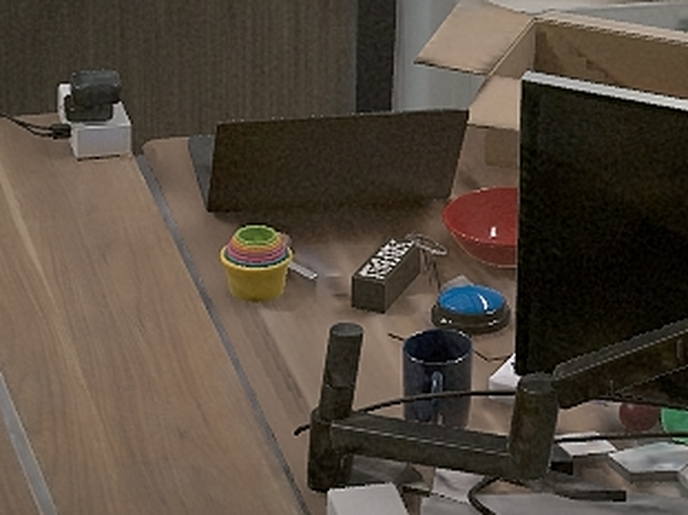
Query: How far from the camera would you say the laptop @ [381, 158] is?
Result: Approx. 4.38 metres.
Query: What is the direct line distance between the laptop @ [381, 158] and the surface at [428, 164]?
Result: Approx. 0.07 metres.
Query: For this image, determine the depth of the surface at [335, 135].
Result: Approx. 4.32 metres.
Query: Tell me the distance from the viewpoint to the black charger @ [89, 89].
Result: Approx. 4.43 metres.
Query: How far is the surface at [248, 434] away from the black charger @ [89, 89]?
Result: Approx. 0.76 metres.
Query: Give the depth of the surface at [377, 138] relative to the camera.
Result: Approx. 4.34 metres.
